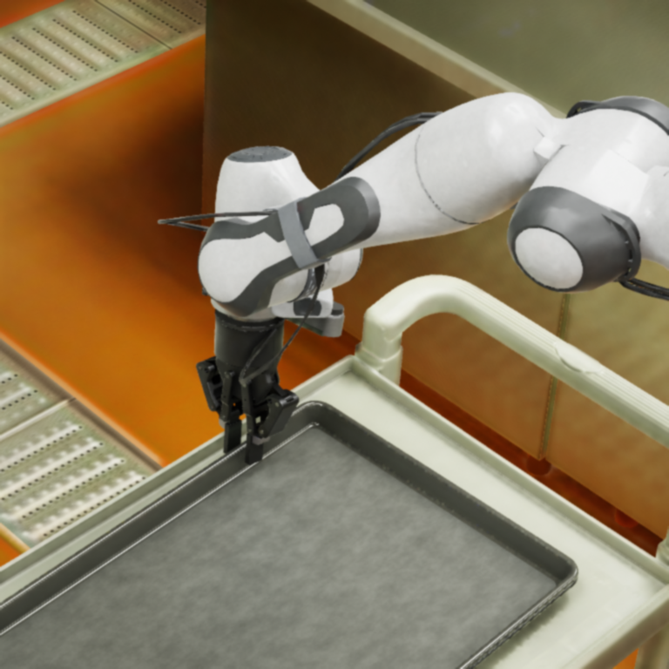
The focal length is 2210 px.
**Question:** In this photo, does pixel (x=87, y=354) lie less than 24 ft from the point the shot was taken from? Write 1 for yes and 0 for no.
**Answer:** 1

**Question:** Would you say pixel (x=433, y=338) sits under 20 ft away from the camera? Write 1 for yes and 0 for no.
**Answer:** 1

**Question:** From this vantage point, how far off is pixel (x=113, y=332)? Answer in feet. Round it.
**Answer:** 13

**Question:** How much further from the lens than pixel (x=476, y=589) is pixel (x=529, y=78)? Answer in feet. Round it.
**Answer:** 3

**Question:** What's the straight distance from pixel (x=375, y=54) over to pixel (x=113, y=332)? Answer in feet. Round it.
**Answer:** 3

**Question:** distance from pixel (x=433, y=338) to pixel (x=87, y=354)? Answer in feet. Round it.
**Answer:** 2

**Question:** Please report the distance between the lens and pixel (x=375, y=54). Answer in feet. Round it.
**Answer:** 11

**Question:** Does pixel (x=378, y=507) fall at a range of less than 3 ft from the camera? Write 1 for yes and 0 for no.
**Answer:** 0

